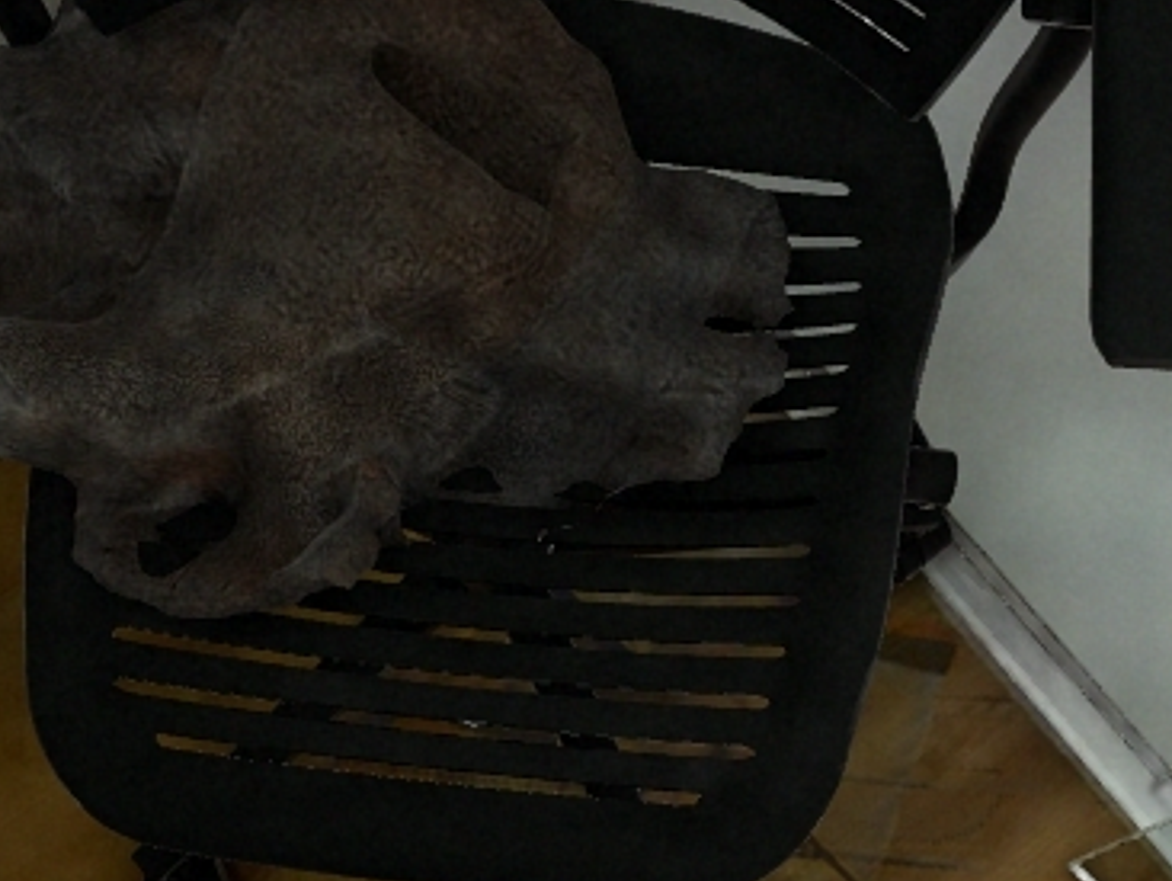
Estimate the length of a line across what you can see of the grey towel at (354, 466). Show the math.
Actual size ≈ 37.9 cm
Edges: (105, 588), (790, 254)
Apparent size = √((790 − 105)² + (588 − 254)²) = 762 px
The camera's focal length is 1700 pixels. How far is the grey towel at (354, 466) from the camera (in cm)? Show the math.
Depth = focal length × actual size / apparent size = 1700 × 37.9 / 762 = 84.6 cm
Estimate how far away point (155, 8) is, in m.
0.817
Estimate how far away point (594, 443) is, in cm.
84.8
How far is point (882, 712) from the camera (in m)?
1.301
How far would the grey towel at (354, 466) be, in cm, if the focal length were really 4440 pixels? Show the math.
Depth = focal length × actual size / apparent size = 4440 × 37.9 / 762 = 220.8 cm
